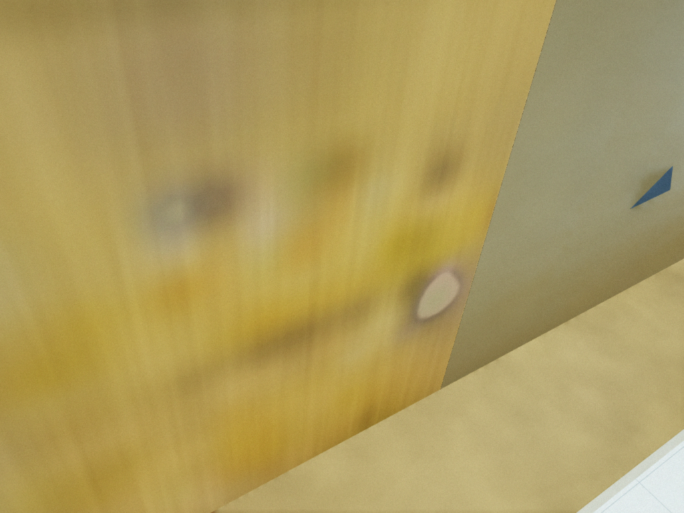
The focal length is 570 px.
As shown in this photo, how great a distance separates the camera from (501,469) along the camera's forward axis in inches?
36.13

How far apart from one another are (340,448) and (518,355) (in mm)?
407

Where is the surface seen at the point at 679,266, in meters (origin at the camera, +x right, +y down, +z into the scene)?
(0.808, 0.025, 1.360)

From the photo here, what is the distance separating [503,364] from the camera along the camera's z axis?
1.087 meters

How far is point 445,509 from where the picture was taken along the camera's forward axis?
0.860m

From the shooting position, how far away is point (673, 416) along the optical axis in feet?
3.354

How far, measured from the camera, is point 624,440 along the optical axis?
3.202ft

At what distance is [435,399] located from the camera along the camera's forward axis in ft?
3.325

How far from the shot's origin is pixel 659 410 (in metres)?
1.030

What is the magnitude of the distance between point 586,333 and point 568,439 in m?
0.276

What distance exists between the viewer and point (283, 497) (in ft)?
2.808

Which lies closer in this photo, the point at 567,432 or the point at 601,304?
the point at 567,432

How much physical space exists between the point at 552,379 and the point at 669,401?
21.4cm

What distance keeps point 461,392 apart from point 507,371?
112 mm

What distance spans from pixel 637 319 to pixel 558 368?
257 millimetres

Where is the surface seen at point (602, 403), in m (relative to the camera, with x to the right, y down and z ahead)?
(0.474, 0.267, 1.034)

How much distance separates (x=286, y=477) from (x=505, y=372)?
17.94 inches

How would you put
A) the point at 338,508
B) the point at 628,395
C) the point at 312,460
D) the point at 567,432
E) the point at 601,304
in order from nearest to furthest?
1. the point at 338,508
2. the point at 312,460
3. the point at 567,432
4. the point at 628,395
5. the point at 601,304

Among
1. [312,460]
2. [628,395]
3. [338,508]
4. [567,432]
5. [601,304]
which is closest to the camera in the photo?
[338,508]

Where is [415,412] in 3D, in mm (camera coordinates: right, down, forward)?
(127, 271, 989)

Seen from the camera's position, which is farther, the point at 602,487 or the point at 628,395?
the point at 628,395

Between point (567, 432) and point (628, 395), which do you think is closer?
point (567, 432)

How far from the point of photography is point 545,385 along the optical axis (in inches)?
41.53
